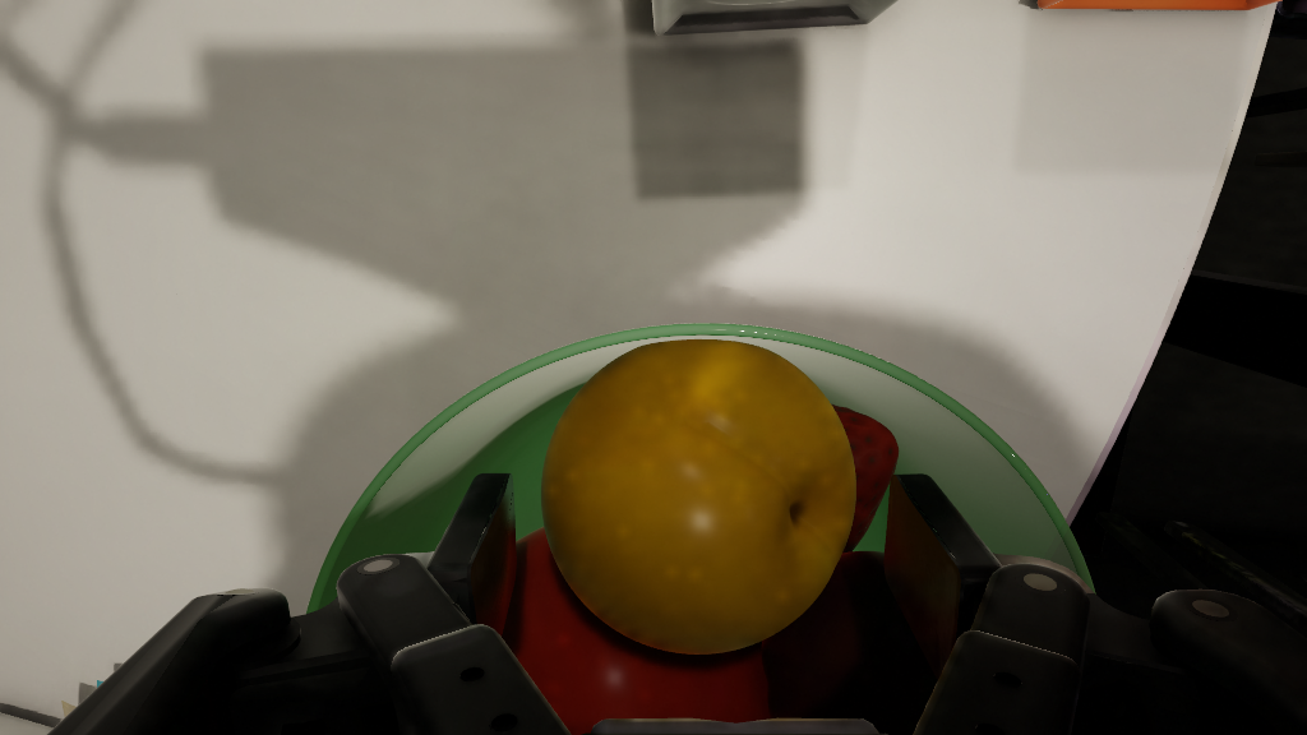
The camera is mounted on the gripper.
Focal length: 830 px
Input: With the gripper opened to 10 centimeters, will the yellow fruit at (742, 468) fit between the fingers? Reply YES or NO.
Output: YES.
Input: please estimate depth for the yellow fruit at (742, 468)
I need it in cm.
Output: Depth: 13.6 centimeters.
